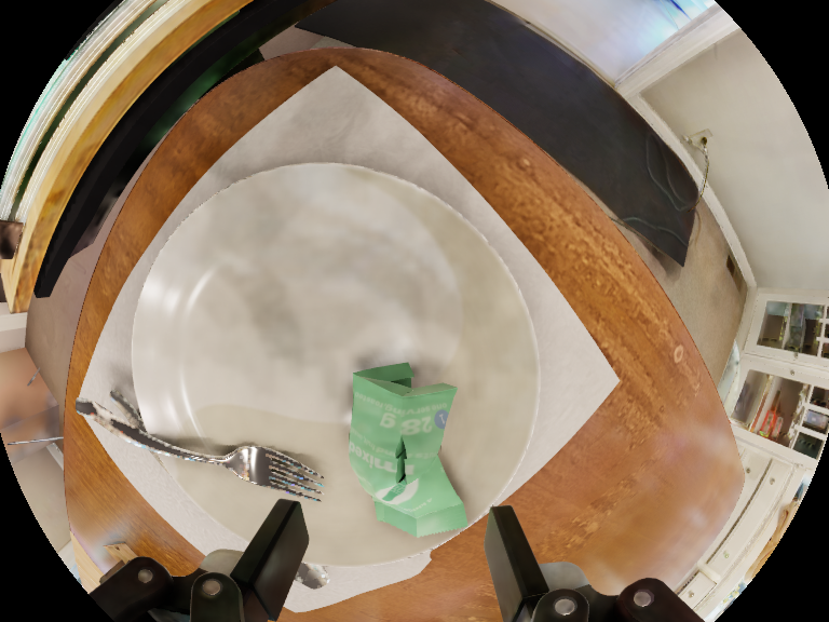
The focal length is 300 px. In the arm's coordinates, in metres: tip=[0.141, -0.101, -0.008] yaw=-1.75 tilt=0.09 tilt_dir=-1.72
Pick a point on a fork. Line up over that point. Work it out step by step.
Fork: at (247, 460)
Spot straight below the gripper: (392, 482)
Gap right in the image ≈ -0.083 m
Gap up in the image ≈ -0.017 m, after correcting for the viewing angle (in raw pixels, the point is above the landing spot)
Image right, in the arm's axes = (cos(yaw), sin(yaw)) = (cos(-1.75), sin(-1.75)) = (-0.178, -0.984)
Image up, in the arm's axes = (-sin(yaw), cos(yaw)) = (0.984, -0.178)
Move = gap right × image right + gap up × image up = -0.083 × (-0.178, -0.984) + (-0.017) × (0.984, -0.178) = (-0.002, 0.085) m
Goal = tip + move = (0.141, -0.101) + (-0.002, 0.085) = (0.139, -0.016) m
Distance to move = √((-0.002)² + 0.085²) = 0.085 m
Lined up before the move (within 0.02 m)? 0.085 ≥ 0.02, so no
